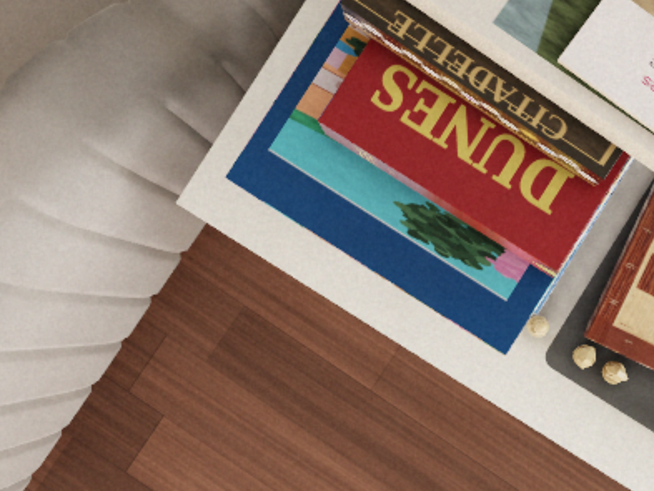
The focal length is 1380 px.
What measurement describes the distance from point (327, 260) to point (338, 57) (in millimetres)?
211

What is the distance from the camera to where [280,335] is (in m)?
1.882

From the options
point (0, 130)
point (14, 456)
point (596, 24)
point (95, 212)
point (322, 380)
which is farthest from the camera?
point (322, 380)

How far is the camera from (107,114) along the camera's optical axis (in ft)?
3.724

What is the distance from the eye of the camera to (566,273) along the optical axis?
1125mm

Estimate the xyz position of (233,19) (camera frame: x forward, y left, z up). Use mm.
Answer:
(1284, 86, 209)

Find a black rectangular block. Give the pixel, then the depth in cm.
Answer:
(576, 170), 88.9 cm

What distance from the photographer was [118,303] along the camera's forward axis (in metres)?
1.465

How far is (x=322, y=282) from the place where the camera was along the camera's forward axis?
1140mm

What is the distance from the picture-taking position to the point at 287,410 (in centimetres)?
187.6

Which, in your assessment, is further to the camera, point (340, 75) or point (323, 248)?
point (323, 248)

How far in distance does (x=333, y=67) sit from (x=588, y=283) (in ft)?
0.965

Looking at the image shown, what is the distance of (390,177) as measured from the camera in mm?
981

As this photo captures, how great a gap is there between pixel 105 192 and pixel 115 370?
768mm

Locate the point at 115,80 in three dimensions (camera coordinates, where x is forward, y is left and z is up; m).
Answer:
(1.161, 0.174, 0.137)

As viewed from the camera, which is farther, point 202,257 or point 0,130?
point 202,257

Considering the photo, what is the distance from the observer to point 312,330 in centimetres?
188.0

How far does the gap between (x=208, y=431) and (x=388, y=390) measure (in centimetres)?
24.8
